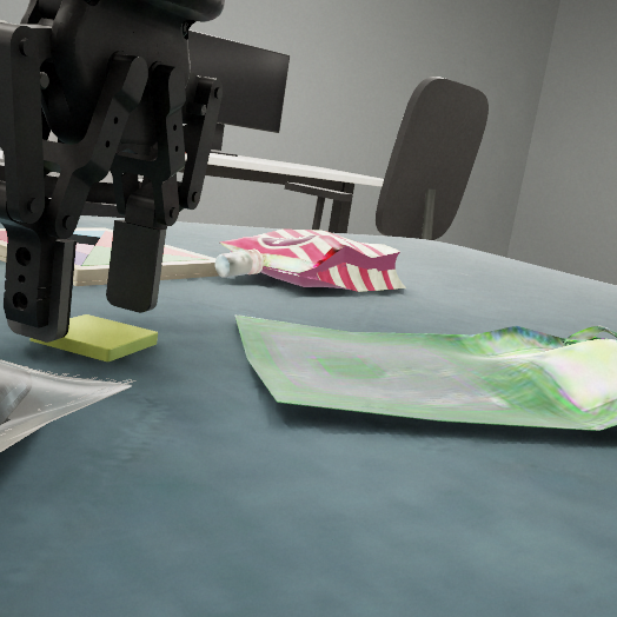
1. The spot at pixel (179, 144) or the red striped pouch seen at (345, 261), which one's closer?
spot at pixel (179, 144)
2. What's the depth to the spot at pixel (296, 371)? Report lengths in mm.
294
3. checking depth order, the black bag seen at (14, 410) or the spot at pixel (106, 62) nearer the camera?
black bag seen at (14, 410)
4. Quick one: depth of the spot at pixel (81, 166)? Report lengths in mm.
249
